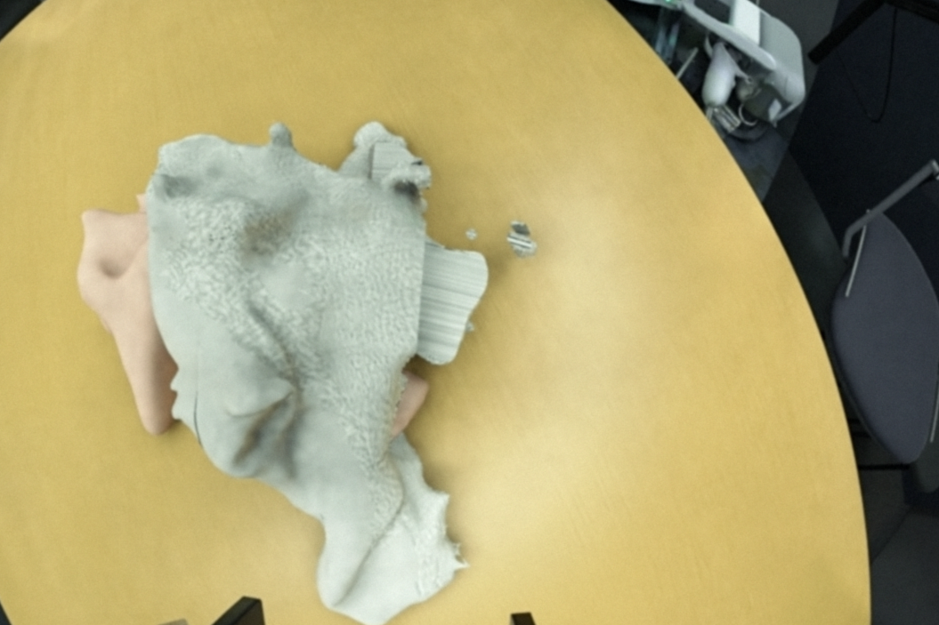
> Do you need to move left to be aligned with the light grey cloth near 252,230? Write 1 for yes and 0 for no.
1
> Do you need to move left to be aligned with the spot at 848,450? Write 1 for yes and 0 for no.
0
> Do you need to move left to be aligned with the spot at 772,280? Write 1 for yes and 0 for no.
0
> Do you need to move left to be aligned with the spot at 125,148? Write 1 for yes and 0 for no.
1
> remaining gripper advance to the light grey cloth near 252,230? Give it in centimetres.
1.1
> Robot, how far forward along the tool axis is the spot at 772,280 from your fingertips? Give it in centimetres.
14.6
